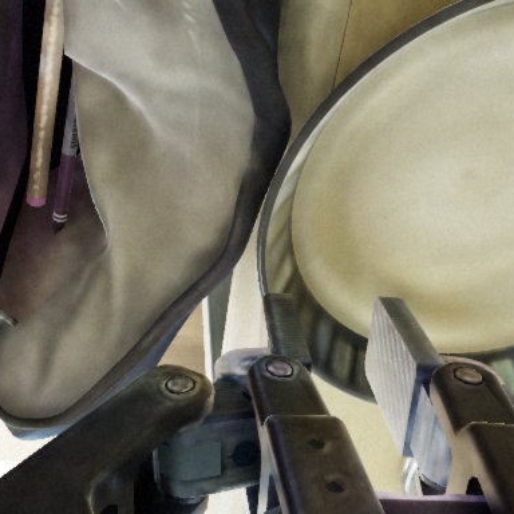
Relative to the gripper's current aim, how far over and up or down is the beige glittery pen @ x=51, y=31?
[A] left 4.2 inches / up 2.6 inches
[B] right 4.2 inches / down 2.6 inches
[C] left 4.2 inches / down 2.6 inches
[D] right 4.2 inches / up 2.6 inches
A

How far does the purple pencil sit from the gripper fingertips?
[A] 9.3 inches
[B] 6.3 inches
A

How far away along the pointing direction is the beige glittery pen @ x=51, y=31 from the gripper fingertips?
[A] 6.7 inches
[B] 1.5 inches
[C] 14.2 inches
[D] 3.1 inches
A

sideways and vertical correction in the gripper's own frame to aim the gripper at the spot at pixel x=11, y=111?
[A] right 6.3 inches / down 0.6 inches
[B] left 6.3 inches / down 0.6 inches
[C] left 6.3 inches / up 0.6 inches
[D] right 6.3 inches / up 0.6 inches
C

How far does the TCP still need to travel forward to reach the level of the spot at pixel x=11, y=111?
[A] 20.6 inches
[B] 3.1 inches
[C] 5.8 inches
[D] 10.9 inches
D

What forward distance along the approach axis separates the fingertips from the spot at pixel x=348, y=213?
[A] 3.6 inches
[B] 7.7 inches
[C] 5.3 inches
C

